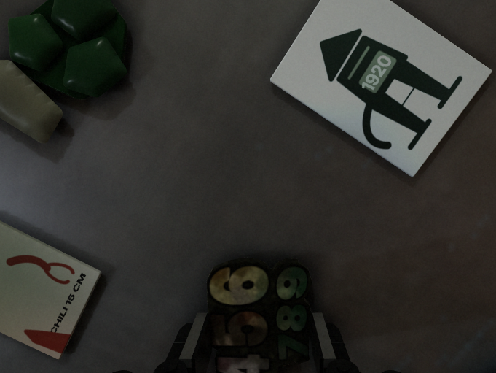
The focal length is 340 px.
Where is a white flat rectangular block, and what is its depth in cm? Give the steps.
Location: (361, 35)
Edges: (305, 23), (452, 123)
Apparent size = √((452 − 305)² + (123 − 23)²) = 178 px
Physical size ≈ 8.0 cm
Depth = focal length × physical size ÷ apparent size = 340 × 8.0 ÷ 178 = 15.3 cm
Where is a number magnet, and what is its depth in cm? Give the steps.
Location: (270, 306)
Edges: (210, 326), (309, 326)
Apparent size = 309 − 210 = 99 px
Physical size ≈ 5.0 cm
Depth = focal length × physical size ÷ apparent size = 340 × 5.0 ÷ 99 = 17.2 cm
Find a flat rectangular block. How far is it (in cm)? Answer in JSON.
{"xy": [19, 274], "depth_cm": 17.0}
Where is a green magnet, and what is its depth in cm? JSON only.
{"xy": [45, 46], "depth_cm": 14.6}
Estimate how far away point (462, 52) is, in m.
0.150
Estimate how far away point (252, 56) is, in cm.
15.4
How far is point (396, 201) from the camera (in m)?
0.166
